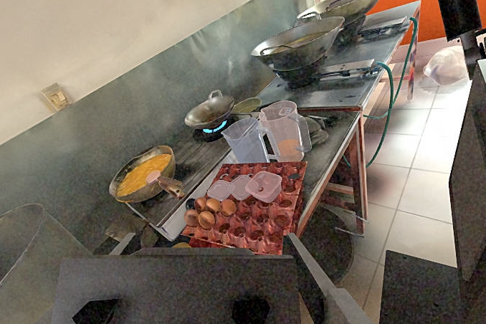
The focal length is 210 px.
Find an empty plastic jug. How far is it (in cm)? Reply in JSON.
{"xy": [250, 147], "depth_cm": 72.8}
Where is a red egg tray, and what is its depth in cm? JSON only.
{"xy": [261, 246], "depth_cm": 46.0}
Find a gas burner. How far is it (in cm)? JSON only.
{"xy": [356, 69], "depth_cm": 110.1}
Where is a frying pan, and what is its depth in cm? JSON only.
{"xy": [137, 159], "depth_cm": 95.3}
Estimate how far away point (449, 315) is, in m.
0.685
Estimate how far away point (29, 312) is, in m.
0.403
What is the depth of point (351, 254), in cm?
113.0
